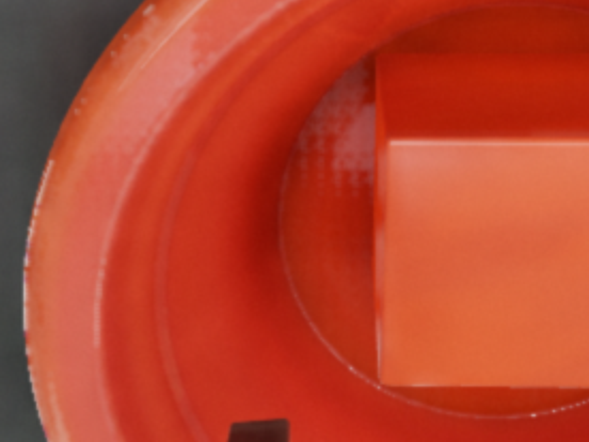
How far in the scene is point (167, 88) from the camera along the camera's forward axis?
0.214 metres

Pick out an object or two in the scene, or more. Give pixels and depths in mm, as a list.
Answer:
- red block (466, 146): 223 mm

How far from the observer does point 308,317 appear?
0.954ft

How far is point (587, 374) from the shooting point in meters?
0.240

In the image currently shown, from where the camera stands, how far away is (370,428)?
0.958ft

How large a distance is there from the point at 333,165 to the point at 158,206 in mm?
50

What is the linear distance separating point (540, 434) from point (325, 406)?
1.87 inches

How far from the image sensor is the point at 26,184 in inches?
11.05

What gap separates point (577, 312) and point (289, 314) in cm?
7.1

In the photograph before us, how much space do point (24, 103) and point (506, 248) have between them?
0.103m

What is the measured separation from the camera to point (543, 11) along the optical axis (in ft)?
0.859

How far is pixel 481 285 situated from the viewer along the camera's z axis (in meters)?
0.233

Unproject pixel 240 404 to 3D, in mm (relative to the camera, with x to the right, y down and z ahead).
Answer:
(-11, 36, 272)

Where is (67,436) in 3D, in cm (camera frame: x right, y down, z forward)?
(-4.0, 3.8, 24.3)

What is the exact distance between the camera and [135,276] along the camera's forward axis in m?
0.240
